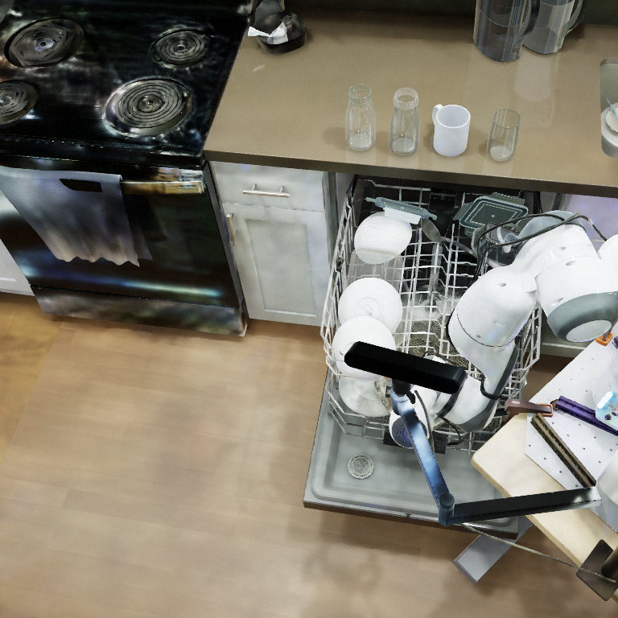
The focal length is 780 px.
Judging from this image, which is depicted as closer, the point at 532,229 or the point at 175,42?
the point at 532,229

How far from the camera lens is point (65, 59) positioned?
2232 millimetres

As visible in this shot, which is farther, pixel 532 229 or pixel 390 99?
pixel 390 99

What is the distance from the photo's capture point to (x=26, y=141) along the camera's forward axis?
6.742ft

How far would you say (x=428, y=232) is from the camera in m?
2.137

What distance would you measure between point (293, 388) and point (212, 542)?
0.572m

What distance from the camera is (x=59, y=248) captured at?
2.308 m

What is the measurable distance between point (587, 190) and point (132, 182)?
114.4 cm

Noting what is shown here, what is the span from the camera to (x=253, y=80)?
7.007 feet

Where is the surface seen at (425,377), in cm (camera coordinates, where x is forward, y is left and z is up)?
(111.0, -16.6, -9.8)

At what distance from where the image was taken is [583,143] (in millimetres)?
1919

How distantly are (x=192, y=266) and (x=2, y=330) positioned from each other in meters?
0.898

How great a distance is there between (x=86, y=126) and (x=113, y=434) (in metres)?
1.036

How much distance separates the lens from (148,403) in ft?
8.631

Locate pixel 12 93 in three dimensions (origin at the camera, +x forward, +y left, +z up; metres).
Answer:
(2.169, 0.829, 0.602)

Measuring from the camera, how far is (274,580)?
227.3 cm
